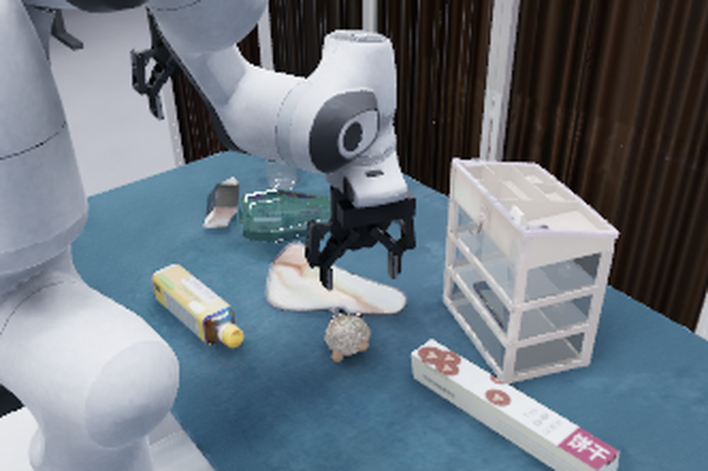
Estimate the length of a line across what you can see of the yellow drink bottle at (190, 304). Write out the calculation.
True size ≈ 6.9 cm
Opposite edges: (179, 319), (206, 285)
Size in the image = √((206 - 179)² + (319 - 285)²) = 43 px
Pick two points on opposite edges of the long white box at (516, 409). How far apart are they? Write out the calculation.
True size ≈ 5.7 cm
Opposite edges: (502, 434), (525, 396)
Size in the image = √((525 - 502)² + (434 - 396)²) = 44 px
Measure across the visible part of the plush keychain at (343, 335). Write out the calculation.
True size ≈ 6.3 cm
Opposite edges: (327, 343), (366, 325)
Size in the image = √((366 - 327)² + (343 - 325)²) = 43 px
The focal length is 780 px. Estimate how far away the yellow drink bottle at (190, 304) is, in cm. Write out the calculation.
Depth = focal length · true size / size in the image = 780 · 6.9 / 43 = 125.2 cm
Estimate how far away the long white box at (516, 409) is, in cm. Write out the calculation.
Depth = focal length · true size / size in the image = 780 · 5.7 / 44 = 101.0 cm
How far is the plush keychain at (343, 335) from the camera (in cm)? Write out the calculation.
Depth = focal length · true size / size in the image = 780 · 6.3 / 43 = 114.3 cm
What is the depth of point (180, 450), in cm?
149.9
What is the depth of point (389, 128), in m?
0.916
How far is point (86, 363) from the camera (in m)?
0.577
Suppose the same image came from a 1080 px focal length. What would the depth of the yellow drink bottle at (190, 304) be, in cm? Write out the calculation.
Depth = focal length · true size / size in the image = 1080 · 6.9 / 43 = 173.3 cm
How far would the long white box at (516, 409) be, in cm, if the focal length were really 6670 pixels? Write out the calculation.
Depth = focal length · true size / size in the image = 6670 · 5.7 / 44 = 864.1 cm
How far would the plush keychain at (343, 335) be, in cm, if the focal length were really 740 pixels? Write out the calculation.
Depth = focal length · true size / size in the image = 740 · 6.3 / 43 = 108.4 cm
